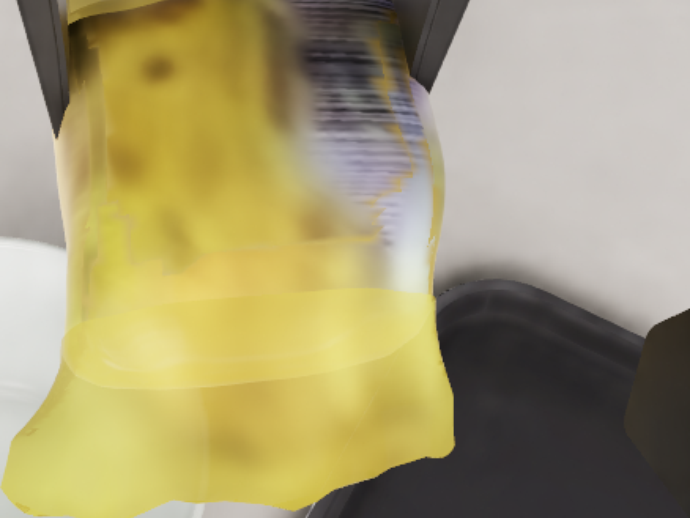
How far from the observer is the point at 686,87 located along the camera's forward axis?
0.375m

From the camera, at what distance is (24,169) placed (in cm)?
31.3

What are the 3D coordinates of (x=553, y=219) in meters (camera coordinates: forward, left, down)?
(0.338, -0.068, -0.013)

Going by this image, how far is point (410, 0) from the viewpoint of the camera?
0.167 metres

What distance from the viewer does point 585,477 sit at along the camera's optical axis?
29.2 cm

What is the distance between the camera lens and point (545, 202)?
0.341 meters

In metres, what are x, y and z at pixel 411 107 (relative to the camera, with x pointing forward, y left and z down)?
(0.161, -0.010, -0.024)

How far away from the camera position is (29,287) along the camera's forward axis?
0.806 ft

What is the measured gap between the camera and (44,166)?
1.032 ft

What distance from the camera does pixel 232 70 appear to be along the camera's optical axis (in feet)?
0.508
